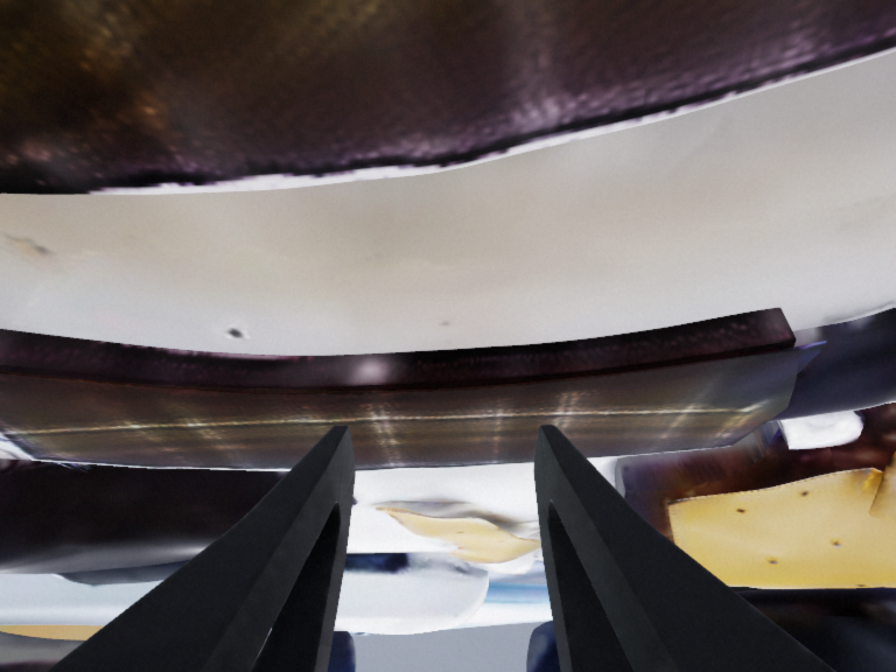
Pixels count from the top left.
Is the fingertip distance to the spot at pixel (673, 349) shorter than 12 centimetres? No.
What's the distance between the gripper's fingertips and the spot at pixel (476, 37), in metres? 0.100 metres.
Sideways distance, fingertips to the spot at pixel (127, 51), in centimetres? Left: 8.1 centimetres.
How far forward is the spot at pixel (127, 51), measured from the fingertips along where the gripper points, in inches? 2.7 inches.
